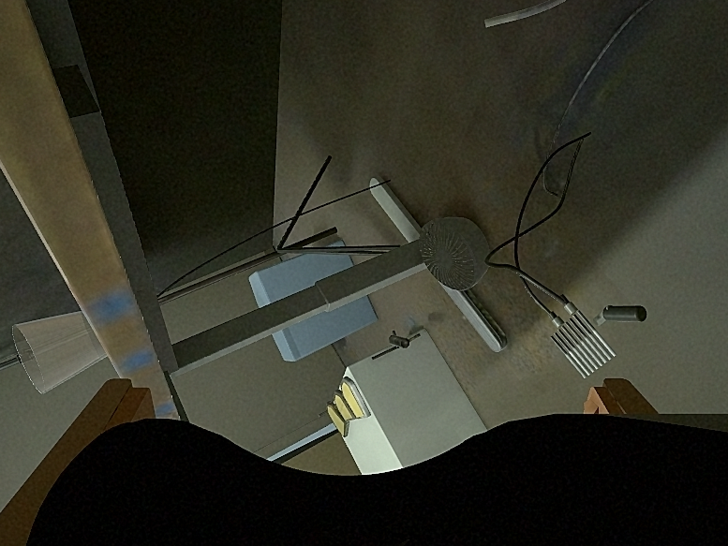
The dark grey disc at x=467, y=254 — depth?
1314 mm
Depth reading at the translucent cup at x=73, y=342?
623 mm
Give me the depth of the spot at pixel x=154, y=155.
1156 mm
When you look at this photo, can you tell me which of the two, the spot at pixel x=510, y=153 or the spot at pixel x=530, y=412, is positioned farther away from the camera that took it?
the spot at pixel x=530, y=412
From the camera's point of view, which is nearer: the spot at pixel x=633, y=170 or the spot at pixel x=354, y=78?
the spot at pixel x=633, y=170
What's the length of the vector from the spot at pixel x=510, y=153 to the translucent cup at x=73, y=342?
941 mm
Range to the spot at pixel x=30, y=494?
64 mm
Depth to the spot at pixel x=509, y=292, please.
1348 mm
